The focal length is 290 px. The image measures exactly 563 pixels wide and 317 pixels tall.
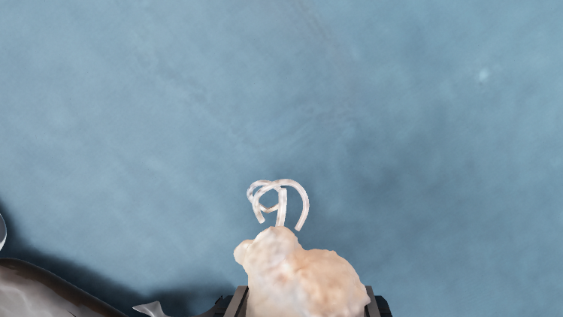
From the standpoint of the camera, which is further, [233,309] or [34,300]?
[34,300]

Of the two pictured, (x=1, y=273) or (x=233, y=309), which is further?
(x=1, y=273)

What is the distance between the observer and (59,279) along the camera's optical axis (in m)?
0.228

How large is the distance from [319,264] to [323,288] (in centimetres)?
1.1

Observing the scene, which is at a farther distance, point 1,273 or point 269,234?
point 1,273

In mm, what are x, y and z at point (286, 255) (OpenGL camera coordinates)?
(4, -49, -147)

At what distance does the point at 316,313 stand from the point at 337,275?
0.069ft

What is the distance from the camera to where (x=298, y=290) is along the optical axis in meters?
0.134

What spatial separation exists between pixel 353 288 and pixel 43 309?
20.6 cm

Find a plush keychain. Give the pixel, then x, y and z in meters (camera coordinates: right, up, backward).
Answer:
[310,288], at (0.015, -0.061, -0.134)

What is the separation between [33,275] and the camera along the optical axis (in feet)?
0.733

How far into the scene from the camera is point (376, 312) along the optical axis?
0.133 m

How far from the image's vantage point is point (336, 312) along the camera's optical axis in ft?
0.424

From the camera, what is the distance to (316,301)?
0.430 ft

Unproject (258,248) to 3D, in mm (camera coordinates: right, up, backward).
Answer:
(-10, -48, -156)

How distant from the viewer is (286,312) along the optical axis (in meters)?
0.135

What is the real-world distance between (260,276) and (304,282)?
0.024m

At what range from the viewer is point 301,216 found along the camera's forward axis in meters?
0.163
